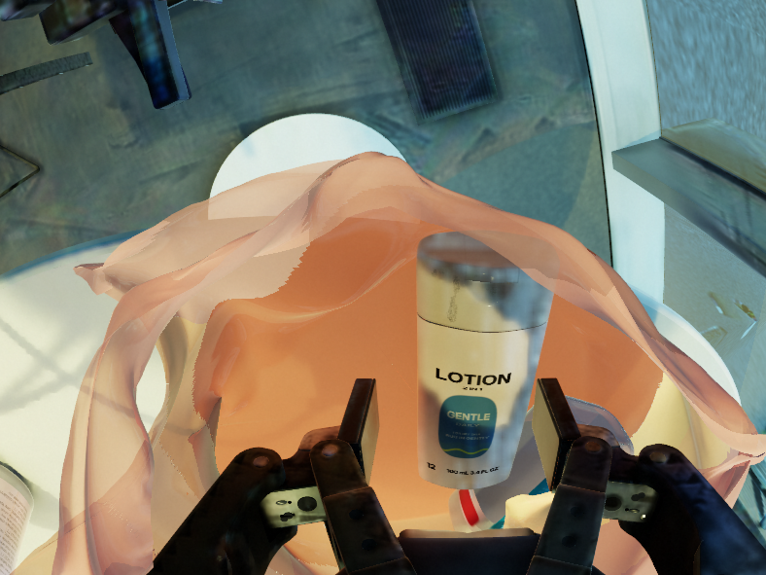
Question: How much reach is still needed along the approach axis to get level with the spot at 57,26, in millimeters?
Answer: The spot at 57,26 is 55 mm ahead.

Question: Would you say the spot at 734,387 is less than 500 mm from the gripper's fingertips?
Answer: Yep.

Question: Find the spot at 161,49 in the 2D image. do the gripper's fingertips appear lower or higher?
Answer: The gripper's fingertips are lower in the 2D image.

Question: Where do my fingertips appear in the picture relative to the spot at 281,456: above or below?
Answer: In the picture, the fingertips are above the spot at 281,456.

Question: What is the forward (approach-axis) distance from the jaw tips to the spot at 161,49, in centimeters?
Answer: 8.5 cm.

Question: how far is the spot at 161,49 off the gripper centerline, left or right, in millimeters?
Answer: Just about 152 mm to the left.

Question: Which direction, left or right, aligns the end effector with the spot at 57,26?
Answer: From what I can see, left.

